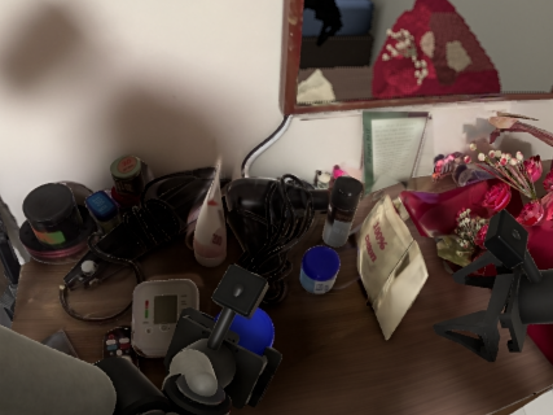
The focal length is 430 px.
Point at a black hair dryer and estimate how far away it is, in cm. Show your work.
Pixel: (258, 213)
Edge pixels: (229, 224), (301, 222)
Size in the image = sqrt((301 - 229)^2 + (224 - 222)^2) = 72 px
True size ≈ 12.3 cm
Distance from the camera = focal length * true size / size in the image = 430 * 12.3 / 72 = 73.5 cm
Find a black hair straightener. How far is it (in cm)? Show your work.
Pixel: (172, 206)
Edge pixels: (116, 257), (206, 167)
Size in the image = sqrt((206 - 116)^2 + (257 - 167)^2) = 127 px
True size ≈ 21.6 cm
Distance from the camera = focal length * true size / size in the image = 430 * 21.6 / 127 = 73.1 cm
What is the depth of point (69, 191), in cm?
65.2
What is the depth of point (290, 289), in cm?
64.4
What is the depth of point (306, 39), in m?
0.564
